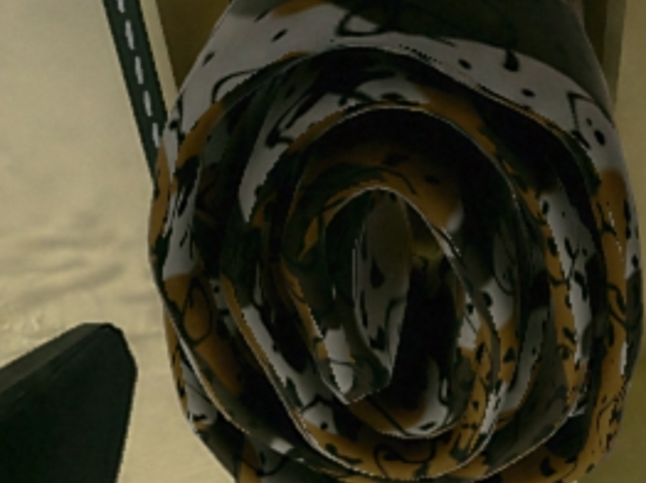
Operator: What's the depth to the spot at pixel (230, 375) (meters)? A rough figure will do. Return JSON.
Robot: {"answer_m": 0.17}
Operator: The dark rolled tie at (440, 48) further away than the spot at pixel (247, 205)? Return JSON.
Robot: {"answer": false}
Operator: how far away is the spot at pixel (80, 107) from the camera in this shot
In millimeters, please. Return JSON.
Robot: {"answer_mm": 235}
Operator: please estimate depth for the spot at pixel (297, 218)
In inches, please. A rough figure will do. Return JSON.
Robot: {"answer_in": 6}
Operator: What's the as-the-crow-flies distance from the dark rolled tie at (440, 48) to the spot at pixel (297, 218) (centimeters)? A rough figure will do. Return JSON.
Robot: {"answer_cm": 3}
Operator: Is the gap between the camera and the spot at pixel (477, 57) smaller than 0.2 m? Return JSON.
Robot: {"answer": true}
